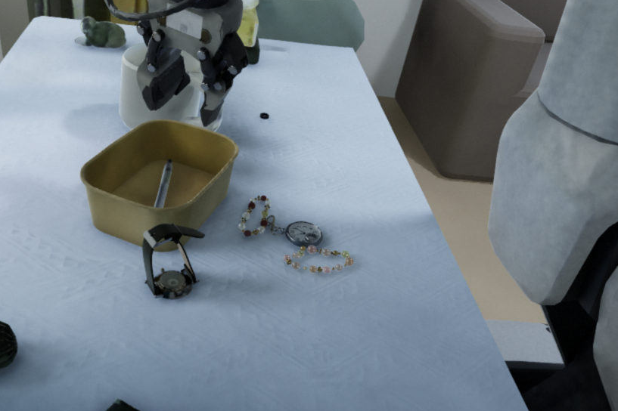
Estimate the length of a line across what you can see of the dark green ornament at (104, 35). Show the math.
Physical span ≈ 7.2 cm
Edge pixels: (81, 30), (126, 41)
Span in pixels = √((126 - 81)² + (41 - 30)²) = 46 px
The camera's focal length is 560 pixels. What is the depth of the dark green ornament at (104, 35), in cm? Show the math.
Depth = focal length × physical span / span in pixels = 560 × 7.2 / 46 = 87.7 cm
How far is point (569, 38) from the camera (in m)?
0.501
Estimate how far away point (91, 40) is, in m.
0.921
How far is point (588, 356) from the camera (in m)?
0.865
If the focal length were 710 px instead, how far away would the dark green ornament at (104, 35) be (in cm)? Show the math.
Depth = focal length × physical span / span in pixels = 710 × 7.2 / 46 = 111.1 cm
